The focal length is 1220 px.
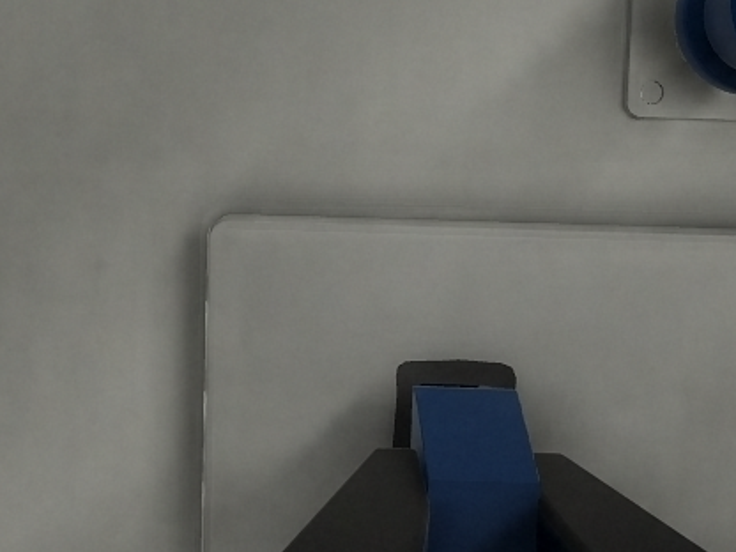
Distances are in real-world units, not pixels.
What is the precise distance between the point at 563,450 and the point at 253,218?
38 millimetres

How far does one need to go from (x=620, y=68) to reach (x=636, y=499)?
0.04m

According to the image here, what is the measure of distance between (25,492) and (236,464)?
2.5 cm

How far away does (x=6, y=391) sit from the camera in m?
0.13

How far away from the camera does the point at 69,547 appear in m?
0.13

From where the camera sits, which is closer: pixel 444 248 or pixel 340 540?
pixel 340 540

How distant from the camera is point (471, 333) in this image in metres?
0.12

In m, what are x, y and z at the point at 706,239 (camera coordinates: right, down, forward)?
(0.033, -0.004, 0.120)

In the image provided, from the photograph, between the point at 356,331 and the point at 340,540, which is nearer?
the point at 340,540

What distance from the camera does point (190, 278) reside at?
0.13 m

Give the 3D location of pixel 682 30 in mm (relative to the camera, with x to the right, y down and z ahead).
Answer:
(29, -22, 112)

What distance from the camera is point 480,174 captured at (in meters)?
0.13

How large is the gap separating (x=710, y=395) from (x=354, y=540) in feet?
0.17

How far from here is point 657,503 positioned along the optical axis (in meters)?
0.12

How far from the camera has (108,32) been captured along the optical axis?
4.92 inches

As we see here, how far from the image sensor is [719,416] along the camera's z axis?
0.400 feet

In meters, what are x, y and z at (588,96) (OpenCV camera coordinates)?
(0.023, -0.019, 0.127)

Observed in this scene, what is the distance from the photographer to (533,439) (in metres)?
0.12
